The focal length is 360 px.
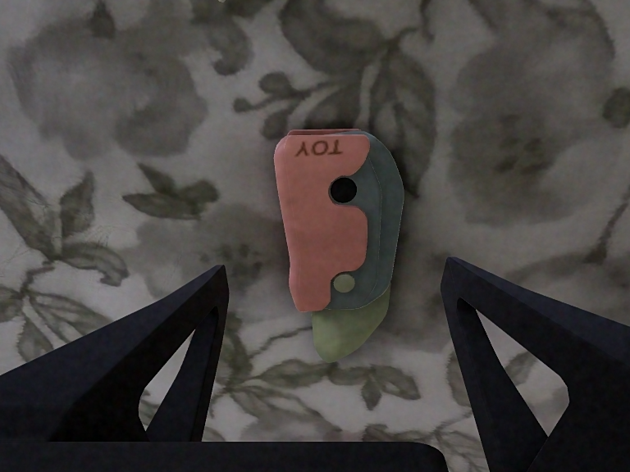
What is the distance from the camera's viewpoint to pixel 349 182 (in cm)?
13.0

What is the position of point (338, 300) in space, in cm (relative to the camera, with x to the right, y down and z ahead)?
(1.0, 2.7, 15.1)

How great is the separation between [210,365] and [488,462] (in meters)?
0.082

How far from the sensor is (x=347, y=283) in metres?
0.146

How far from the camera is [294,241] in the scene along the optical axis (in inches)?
5.41

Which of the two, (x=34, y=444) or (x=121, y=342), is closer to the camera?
(x=34, y=444)

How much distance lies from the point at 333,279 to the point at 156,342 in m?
0.082

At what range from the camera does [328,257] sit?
140 millimetres

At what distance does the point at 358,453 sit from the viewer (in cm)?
4.6

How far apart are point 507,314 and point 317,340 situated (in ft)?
0.311

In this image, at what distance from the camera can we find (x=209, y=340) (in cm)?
11.1

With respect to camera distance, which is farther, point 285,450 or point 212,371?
point 212,371

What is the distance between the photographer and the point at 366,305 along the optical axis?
0.154 m

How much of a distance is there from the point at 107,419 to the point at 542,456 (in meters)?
0.084

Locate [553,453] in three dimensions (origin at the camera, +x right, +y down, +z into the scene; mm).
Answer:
(47, 43, 72)

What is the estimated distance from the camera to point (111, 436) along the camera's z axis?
0.060 meters

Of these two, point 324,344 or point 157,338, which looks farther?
point 324,344
